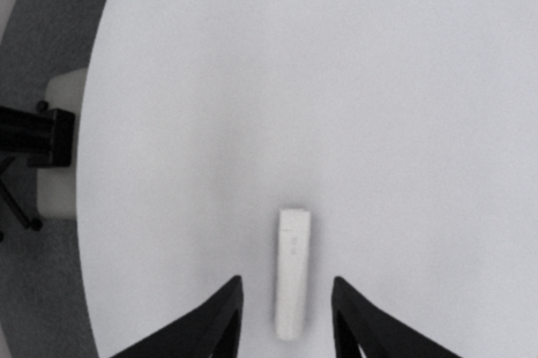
### Grasp planning: width of the white tube at (290, 235)?
1.9 centimeters

### How long is the white tube at (290, 235)?
6.2 centimeters

